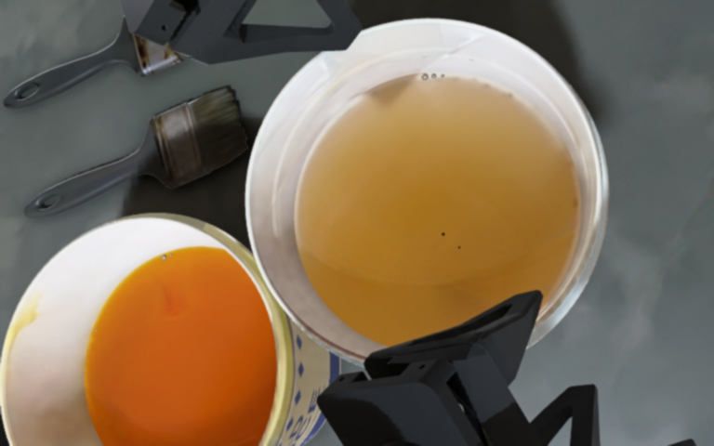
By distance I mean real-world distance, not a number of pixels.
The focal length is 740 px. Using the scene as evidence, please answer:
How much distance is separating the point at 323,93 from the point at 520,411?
225mm

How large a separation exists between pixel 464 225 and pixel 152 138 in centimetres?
30.8

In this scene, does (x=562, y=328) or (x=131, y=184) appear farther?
(x=131, y=184)

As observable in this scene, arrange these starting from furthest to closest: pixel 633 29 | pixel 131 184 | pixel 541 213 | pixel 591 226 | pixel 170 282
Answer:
1. pixel 131 184
2. pixel 633 29
3. pixel 170 282
4. pixel 541 213
5. pixel 591 226

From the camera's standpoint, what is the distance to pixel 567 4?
549mm

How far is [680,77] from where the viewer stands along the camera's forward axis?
1.705 ft

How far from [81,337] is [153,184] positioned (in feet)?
0.539

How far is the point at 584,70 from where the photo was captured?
53.8cm

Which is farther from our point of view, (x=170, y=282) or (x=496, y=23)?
(x=496, y=23)

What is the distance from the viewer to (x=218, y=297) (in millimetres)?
482

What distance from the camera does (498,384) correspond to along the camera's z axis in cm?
25.2

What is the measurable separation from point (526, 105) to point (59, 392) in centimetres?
33.8

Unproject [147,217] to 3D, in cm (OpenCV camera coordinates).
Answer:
(-12.0, -0.3, 42.2)

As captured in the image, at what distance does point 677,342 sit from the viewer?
49.3 centimetres

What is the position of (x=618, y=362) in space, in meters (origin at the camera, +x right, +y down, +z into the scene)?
(0.177, 0.095, 0.500)

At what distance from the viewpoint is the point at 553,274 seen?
0.395m

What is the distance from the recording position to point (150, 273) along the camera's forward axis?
1.632 feet
